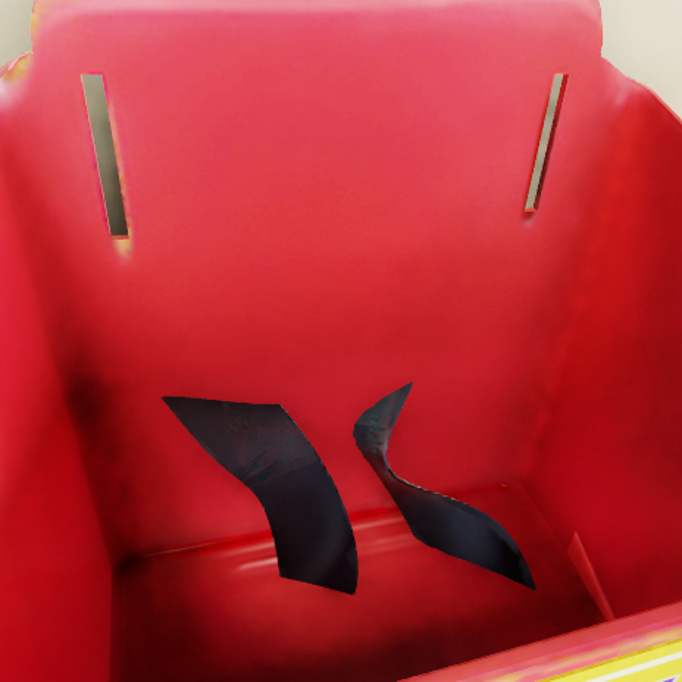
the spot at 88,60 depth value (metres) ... 0.117
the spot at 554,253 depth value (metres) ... 0.176
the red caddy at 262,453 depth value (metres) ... 0.164
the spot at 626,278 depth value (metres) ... 0.159
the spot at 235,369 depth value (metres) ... 0.167
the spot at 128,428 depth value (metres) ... 0.168
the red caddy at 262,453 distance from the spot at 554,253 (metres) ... 0.103
